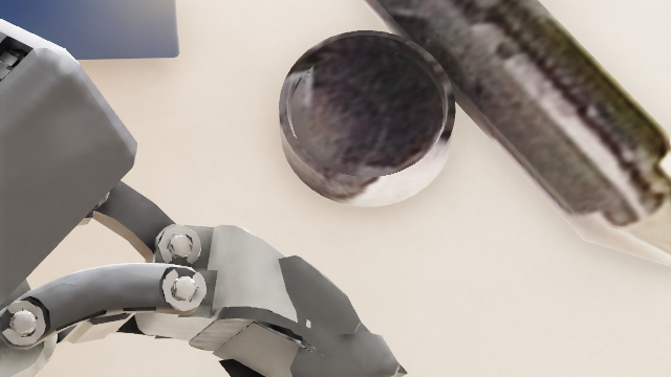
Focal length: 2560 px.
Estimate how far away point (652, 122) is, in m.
0.631
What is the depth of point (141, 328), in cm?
55.1
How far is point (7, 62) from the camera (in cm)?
42.3
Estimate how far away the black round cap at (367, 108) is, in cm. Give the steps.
Real span ≈ 4.5 cm
Edge pixels: (367, 30), (367, 207)
Span in pixels = 207 − 30 = 177 px
Depth = focal length × real span ÷ span in pixels = 2560 × 4.5 ÷ 177 = 65.1 cm
